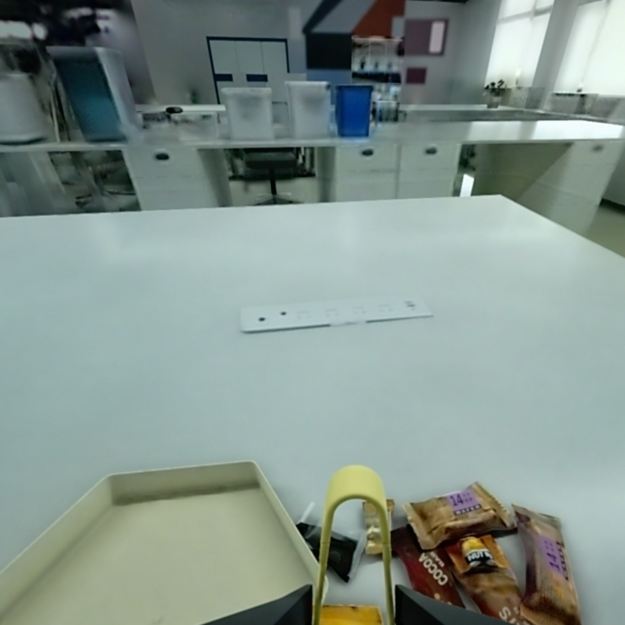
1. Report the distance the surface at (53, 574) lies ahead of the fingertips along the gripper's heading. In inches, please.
Measured along the approach axis, the fingertips are short of the surface at (53, 574) by 4.6 in.
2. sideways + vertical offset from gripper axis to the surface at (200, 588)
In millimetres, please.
The in-plane displacement from the gripper axis to the surface at (200, 588) amounts to 106 mm left and 54 mm down.
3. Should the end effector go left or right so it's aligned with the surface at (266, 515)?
The surface at (266, 515) is positioned to the gripper's left.
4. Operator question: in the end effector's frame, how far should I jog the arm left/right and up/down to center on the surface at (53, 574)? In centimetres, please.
To center the surface at (53, 574) on the tool axis, the gripper moves 21.4 cm left and 4.8 cm down.
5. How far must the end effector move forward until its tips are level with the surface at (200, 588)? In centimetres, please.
The surface at (200, 588) lies ahead of the gripper tips, along the gripper axis, by 11.1 cm.
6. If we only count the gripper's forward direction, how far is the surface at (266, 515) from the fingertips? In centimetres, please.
The forward offset of the surface at (266, 515) from the gripper's fingertips along the gripper's pointing direction is 14.8 cm.
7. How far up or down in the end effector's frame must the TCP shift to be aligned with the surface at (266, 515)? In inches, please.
The gripper's vertical error to the surface at (266, 515), expressed in its own frame, is 0.8 in down.
